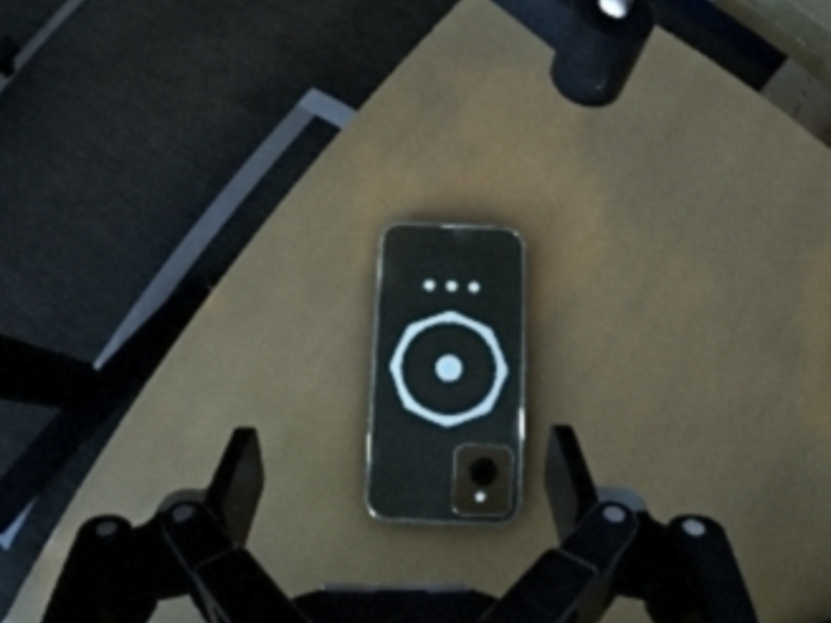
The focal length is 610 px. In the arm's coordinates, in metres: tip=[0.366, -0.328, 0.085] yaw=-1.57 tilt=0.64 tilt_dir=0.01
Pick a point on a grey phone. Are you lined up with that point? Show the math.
Grey phone: pixel (434, 340)
Spot straight below the gripper: (408, 440)
Gap right in the image ≈ 0.012 m
Gap up in the image ≈ 0.048 m
Image right, in the arm's axes = (cos(yaw), sin(yaw)) = (cos(-1.57), sin(-1.57)) = (0.001, -1.000)
Image up, in the arm's axes = (-sin(yaw), cos(yaw)) = (1.000, 0.001)
Move = gap right × image right + gap up × image up = 0.012 × (0.001, -1.000) + 0.048 × (1.000, 0.001) = (0.048, -0.012) m
Goal = tip + move = (0.366, -0.328) + (0.048, -0.012) = (0.414, -0.340) m
Length of the move = √(0.048² + (-0.012)²) = 0.049 m
Lined up (within 0.02 m)? 0.049 ≥ 0.02, so no
